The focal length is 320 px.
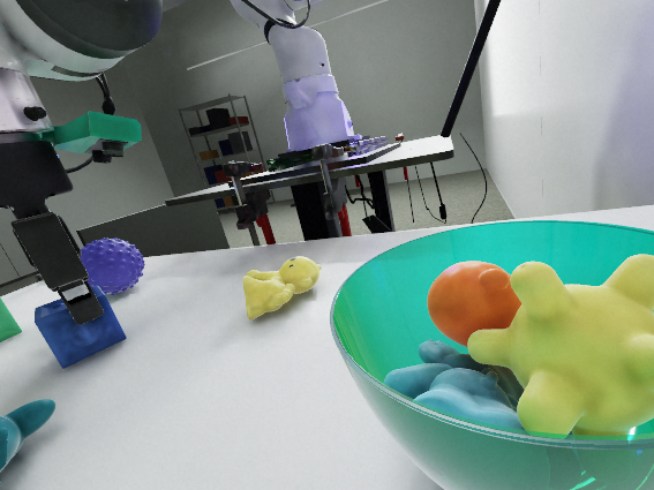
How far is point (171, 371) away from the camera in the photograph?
27.4 centimetres

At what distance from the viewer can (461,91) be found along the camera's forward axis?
844 mm

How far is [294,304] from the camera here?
0.336 metres

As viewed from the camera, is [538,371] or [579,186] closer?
[538,371]

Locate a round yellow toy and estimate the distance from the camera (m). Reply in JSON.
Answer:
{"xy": [600, 387], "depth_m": 0.082}

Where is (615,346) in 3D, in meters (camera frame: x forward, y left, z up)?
(0.081, -0.081, -0.028)

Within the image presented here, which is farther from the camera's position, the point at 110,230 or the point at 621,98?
the point at 110,230

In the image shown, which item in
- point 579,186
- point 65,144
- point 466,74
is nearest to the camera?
point 65,144

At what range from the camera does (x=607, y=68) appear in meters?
0.697

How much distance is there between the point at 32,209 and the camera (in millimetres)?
295

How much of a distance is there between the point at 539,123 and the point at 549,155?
0.696 ft

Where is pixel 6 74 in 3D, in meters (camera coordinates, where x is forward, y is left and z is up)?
(0.281, 0.256, 0.138)

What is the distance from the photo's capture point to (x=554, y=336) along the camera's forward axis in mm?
91

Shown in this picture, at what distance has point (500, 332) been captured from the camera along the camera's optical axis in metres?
0.116

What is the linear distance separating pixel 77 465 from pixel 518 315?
260mm

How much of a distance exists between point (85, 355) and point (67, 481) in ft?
0.542

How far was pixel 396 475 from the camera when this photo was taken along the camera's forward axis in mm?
144

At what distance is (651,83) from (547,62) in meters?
0.770
